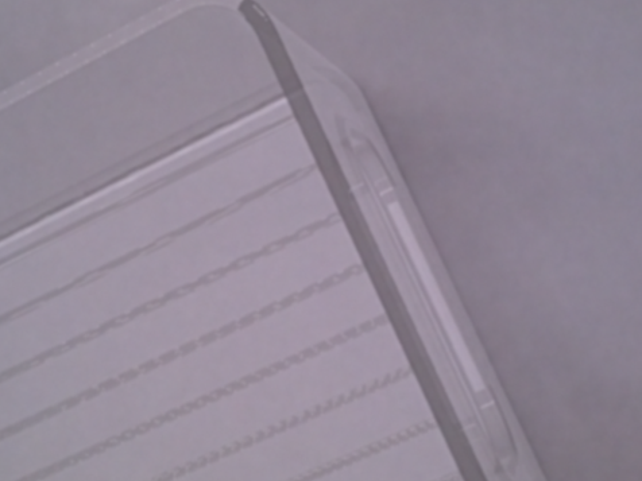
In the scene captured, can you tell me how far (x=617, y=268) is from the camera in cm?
21.9

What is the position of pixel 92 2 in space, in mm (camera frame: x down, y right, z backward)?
(-47, -45, -239)

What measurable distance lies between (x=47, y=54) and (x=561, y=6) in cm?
9.9

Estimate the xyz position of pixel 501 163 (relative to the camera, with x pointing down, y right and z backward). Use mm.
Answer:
(-14, 32, -223)

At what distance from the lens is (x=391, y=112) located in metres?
0.227

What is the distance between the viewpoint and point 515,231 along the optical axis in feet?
0.731

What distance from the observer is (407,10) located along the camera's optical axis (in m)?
0.226

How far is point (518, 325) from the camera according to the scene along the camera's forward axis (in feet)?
0.731

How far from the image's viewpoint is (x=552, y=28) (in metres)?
0.221

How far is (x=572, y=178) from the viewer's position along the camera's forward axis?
0.724ft

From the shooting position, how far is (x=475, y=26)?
8.81 inches

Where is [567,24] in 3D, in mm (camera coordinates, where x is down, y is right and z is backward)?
(-38, 44, -220)

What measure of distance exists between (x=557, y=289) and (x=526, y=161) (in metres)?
0.023

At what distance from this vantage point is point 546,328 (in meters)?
0.222

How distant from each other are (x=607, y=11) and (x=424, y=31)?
0.032 metres
